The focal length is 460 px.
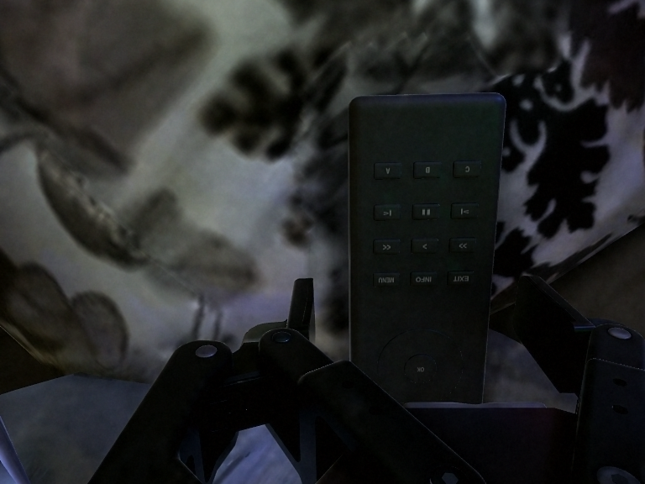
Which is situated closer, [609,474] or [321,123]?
[609,474]

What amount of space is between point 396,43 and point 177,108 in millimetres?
76

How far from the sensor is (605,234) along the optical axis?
18.6 cm

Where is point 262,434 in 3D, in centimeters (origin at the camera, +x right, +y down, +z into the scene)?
(-2.6, 8.2, 19.4)

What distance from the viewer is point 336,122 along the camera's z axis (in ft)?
0.517

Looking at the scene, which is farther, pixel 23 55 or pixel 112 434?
pixel 112 434

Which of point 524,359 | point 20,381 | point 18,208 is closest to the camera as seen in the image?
point 18,208

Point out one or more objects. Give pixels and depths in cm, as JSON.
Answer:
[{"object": "black remote", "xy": [401, 183], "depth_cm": 15.2}]

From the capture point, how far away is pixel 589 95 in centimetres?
15.3

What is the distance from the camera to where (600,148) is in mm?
163

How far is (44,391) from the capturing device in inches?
8.21

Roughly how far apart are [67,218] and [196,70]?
7.6 cm

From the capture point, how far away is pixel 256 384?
11.1 cm

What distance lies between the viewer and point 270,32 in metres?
0.145

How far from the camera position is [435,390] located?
0.171 m

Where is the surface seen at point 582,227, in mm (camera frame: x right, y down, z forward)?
(101, -6, 178)

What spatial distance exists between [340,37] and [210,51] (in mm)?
42

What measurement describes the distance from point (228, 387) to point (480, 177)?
0.102 meters
